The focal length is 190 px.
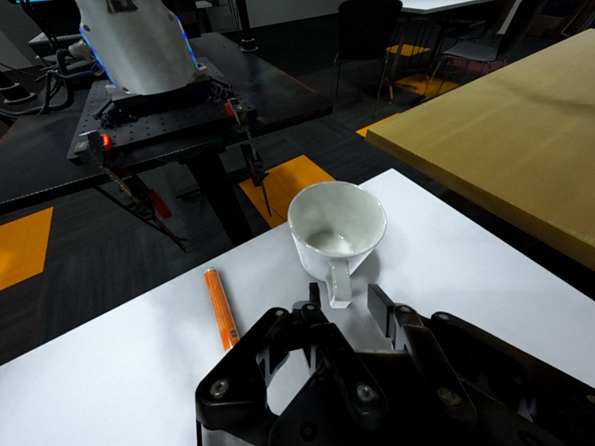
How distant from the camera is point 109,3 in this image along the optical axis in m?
0.26

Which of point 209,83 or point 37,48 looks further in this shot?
point 37,48

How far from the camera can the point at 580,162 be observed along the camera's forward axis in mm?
343

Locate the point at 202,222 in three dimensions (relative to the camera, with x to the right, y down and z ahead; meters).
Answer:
(-0.621, -0.007, 1.233)

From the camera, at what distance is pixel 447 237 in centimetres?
26.5

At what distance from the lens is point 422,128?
17.14 inches

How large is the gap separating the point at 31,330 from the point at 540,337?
66.82 inches

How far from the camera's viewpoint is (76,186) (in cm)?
27.0

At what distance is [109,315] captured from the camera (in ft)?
0.73

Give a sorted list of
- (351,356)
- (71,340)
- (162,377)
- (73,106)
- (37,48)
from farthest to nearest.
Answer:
(37,48), (73,106), (71,340), (162,377), (351,356)

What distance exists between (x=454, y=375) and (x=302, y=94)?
0.49 m

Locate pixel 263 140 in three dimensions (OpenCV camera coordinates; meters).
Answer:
(-0.322, -0.788, 1.799)

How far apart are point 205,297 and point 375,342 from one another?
199 millimetres

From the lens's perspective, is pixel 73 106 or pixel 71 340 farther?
pixel 73 106

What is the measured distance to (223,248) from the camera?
3.631 feet

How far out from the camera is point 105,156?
29.6cm

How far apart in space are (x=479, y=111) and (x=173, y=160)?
0.70 m
